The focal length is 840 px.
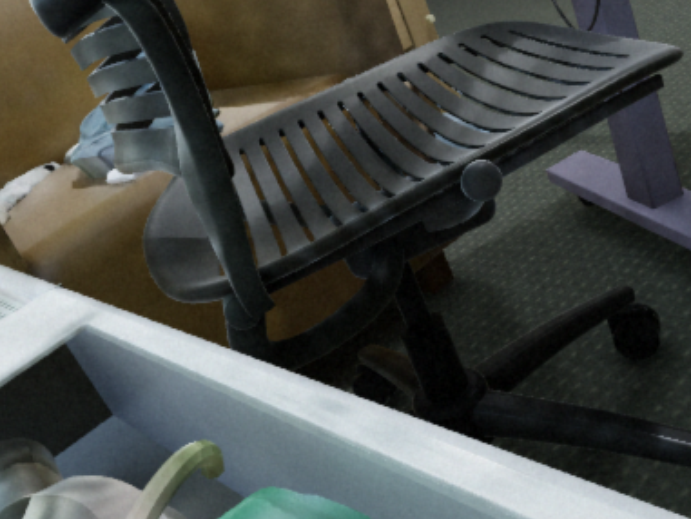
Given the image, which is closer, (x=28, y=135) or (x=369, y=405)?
(x=369, y=405)

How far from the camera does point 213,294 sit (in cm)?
60.0

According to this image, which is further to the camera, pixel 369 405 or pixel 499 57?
pixel 499 57

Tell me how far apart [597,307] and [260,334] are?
1.951ft

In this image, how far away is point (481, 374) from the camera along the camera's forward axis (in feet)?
3.056

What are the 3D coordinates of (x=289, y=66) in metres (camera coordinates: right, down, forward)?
(-0.095, -0.328, 1.443)

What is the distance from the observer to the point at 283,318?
1.249 m

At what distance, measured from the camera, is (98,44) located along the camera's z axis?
0.623 metres

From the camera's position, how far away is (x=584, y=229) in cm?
150.2

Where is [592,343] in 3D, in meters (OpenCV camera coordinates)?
(0.353, 0.121, 1.187)

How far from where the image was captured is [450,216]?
0.686 m

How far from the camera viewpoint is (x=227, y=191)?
1.780ft

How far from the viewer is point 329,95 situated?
3.307 feet

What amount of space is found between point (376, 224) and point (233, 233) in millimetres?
109

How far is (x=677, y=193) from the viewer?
1272mm

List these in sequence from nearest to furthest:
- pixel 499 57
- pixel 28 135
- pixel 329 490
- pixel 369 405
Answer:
pixel 369 405, pixel 329 490, pixel 499 57, pixel 28 135

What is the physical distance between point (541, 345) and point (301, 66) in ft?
2.208

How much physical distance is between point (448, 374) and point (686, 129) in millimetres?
1075

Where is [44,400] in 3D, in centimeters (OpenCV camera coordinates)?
(-10.7, 5.0, 30.4)

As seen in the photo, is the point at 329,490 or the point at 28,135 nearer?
the point at 329,490

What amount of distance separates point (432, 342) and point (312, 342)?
0.827 feet

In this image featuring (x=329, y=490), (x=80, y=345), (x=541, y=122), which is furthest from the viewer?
(x=541, y=122)

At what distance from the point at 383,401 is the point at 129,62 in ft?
2.486
